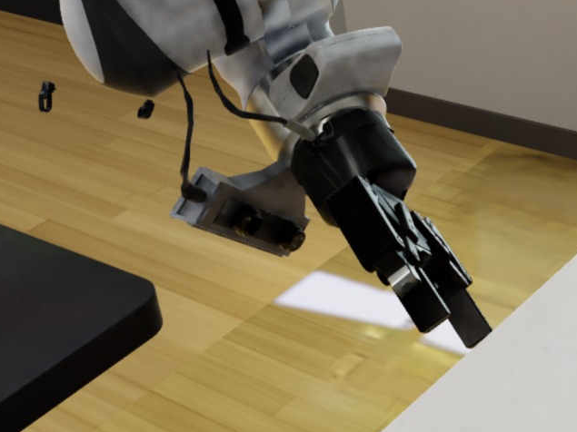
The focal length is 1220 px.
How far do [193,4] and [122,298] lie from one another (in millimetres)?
187

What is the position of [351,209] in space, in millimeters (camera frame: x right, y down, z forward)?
(39, -4, 756)

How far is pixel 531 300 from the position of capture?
62.3 centimetres

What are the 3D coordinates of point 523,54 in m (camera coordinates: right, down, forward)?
(0.485, -0.334, 2.497)

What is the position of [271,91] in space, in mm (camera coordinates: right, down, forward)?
(-11, -84, 829)

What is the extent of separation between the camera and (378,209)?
29.47 inches

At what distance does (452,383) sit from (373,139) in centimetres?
27.2

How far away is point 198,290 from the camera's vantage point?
2.30 m

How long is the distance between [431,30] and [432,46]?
3.8 centimetres

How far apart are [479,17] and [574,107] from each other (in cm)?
27.7

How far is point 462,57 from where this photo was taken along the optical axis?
261.7cm

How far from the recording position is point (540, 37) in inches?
96.36

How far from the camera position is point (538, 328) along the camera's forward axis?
601mm

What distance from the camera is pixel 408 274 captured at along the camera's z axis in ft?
2.43

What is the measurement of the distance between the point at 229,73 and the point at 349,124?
0.11 m

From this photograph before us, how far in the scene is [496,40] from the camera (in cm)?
253.0

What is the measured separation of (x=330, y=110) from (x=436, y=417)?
0.32 m

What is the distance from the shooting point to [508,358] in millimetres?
584
